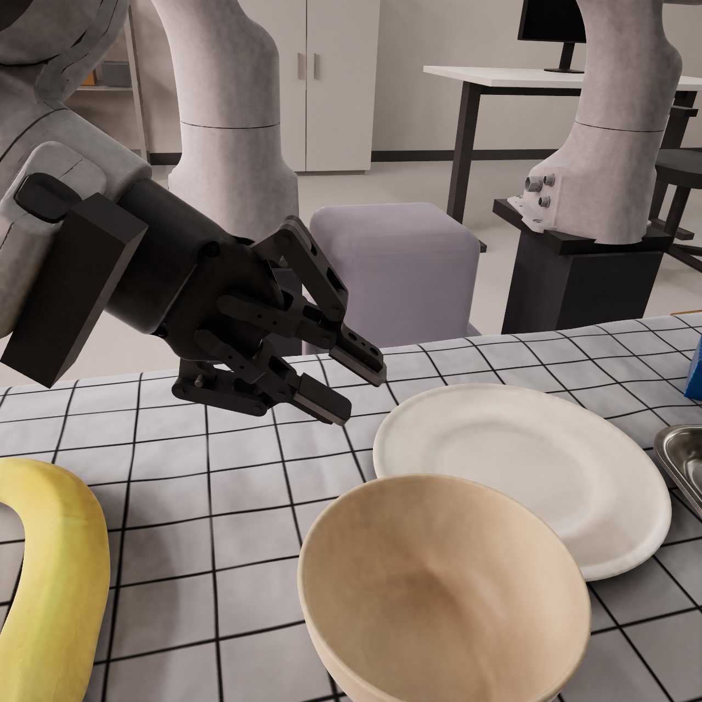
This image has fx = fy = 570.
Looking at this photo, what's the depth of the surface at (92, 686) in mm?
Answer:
249 millimeters
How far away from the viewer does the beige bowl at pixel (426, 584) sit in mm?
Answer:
290 millimeters
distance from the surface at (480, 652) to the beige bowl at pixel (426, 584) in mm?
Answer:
40 millimeters
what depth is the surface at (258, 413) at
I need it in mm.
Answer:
353 millimeters
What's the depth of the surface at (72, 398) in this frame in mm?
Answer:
427 millimeters
